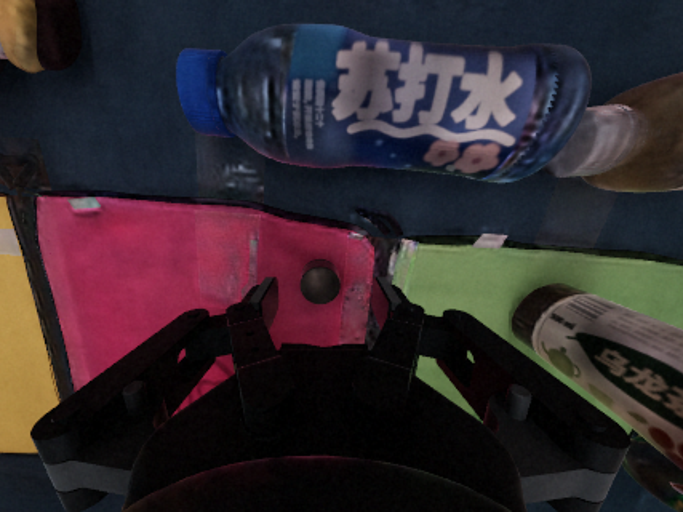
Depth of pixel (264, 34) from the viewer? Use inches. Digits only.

4.4

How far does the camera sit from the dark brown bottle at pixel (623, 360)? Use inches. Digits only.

6.2

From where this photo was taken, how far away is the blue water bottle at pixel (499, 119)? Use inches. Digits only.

5.0

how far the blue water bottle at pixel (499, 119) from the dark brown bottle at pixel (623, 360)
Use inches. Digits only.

6.2

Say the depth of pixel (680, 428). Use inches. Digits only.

5.2

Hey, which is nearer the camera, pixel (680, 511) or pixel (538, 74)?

pixel (538, 74)

